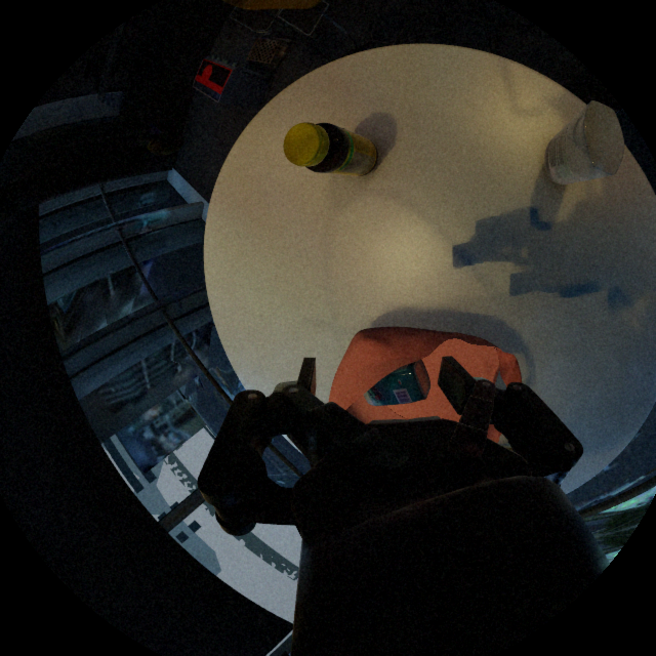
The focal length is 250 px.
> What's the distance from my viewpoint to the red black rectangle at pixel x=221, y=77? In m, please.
0.933 metres
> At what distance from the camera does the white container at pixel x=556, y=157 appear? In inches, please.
4.2 inches
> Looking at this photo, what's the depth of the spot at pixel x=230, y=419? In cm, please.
8.9 centimetres
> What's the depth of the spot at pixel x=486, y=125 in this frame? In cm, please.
15.3 centimetres
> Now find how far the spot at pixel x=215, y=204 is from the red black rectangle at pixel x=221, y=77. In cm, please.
151.4 centimetres
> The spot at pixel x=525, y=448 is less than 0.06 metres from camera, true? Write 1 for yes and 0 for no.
0
